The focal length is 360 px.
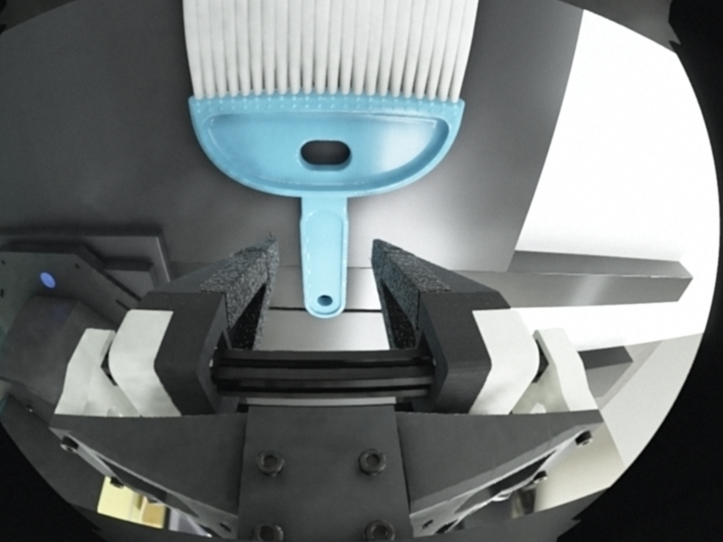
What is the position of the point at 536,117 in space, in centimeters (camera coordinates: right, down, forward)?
(9.2, -8.0, 16.1)

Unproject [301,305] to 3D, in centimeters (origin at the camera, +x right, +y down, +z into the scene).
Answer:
(-3.9, 2.3, 23.3)

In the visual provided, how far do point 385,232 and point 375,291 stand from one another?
44 millimetres

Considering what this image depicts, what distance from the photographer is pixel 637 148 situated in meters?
0.199

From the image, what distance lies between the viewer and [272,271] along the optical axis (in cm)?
15.9

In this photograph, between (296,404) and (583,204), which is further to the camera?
(296,404)

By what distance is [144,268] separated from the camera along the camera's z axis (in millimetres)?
187

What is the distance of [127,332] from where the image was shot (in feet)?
0.267

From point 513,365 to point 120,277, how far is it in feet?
0.698

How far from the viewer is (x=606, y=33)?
0.150 meters

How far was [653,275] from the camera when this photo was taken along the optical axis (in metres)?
0.246

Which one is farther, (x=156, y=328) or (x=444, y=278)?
(x=444, y=278)

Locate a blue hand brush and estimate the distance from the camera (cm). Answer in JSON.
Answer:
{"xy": [263, 139], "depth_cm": 15.3}

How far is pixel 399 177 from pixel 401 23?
72 millimetres

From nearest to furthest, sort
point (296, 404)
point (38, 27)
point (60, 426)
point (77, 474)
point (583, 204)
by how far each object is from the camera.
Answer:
point (60, 426), point (38, 27), point (77, 474), point (583, 204), point (296, 404)

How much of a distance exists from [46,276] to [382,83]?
23.7 cm

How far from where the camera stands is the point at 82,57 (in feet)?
0.391

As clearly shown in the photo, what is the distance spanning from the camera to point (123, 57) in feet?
0.410
